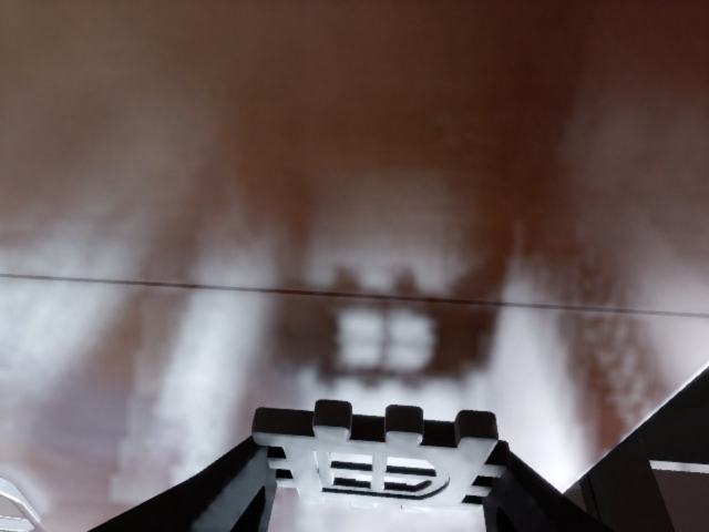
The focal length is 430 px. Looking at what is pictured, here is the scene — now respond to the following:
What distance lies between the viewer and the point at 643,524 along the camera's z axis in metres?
0.588

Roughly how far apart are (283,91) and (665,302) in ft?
0.246

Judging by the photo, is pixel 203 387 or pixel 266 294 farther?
pixel 203 387

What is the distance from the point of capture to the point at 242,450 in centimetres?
9.0

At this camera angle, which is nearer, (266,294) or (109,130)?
(109,130)

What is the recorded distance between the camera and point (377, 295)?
3.27 inches

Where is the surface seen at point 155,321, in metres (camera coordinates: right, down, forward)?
(-0.044, 0.012, 0.096)

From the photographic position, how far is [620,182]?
0.200 ft

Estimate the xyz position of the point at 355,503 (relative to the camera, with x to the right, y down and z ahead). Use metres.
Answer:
(0.000, 0.064, 0.117)

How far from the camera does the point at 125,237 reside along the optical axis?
7.7 cm

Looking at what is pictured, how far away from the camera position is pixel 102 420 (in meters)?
0.140

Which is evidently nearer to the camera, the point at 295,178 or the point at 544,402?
the point at 295,178

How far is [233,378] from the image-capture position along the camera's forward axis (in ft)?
0.369

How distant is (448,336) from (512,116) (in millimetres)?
49

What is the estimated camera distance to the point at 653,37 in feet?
0.156

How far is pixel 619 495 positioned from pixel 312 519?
0.596m

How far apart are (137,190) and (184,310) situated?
3.2 centimetres

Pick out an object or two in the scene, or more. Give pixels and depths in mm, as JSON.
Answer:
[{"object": "grey grid block", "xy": [466, 480], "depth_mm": 97}]
